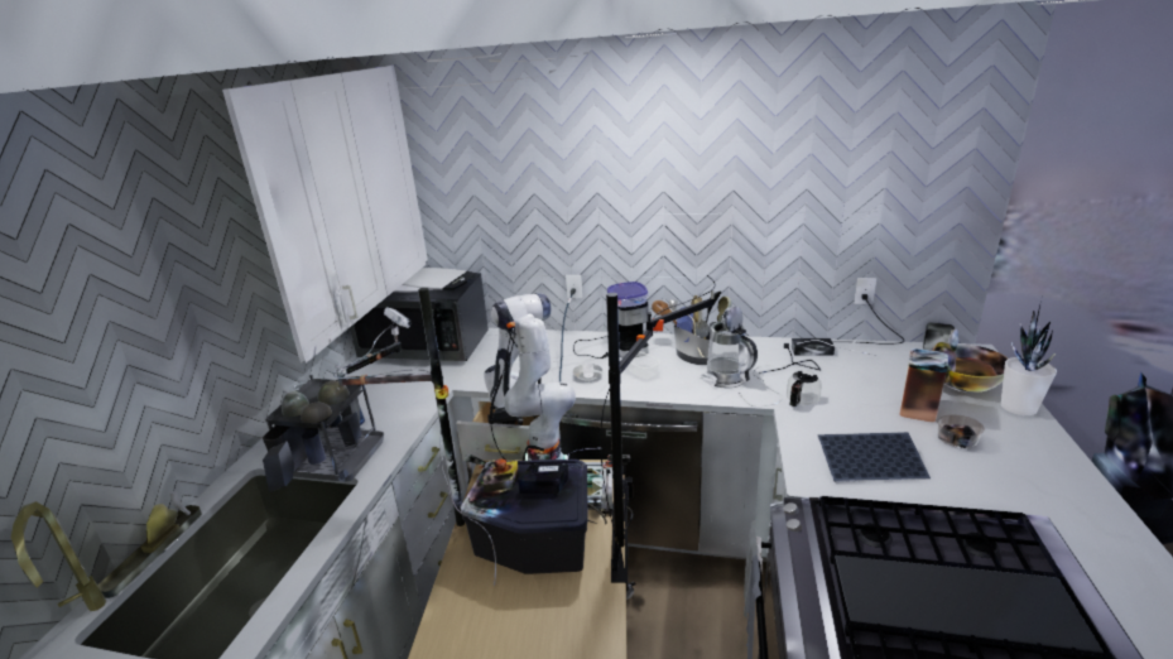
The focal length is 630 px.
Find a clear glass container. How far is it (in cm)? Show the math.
Position in the image: (731, 341)
Endpoints: (732, 307), (732, 383)
Size in pixels = 383 − 307 = 76 px
True size ≈ 32.1 cm
Distance = focal length × true size ÷ size in pixels = 630 × 32.1 ÷ 76 = 266.1 cm
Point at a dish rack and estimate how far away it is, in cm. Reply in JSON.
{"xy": [337, 465], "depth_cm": 230.3}
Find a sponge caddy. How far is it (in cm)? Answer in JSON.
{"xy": [130, 568], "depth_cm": 192.6}
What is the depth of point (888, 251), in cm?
269.3
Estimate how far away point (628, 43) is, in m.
2.573
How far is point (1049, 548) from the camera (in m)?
1.698
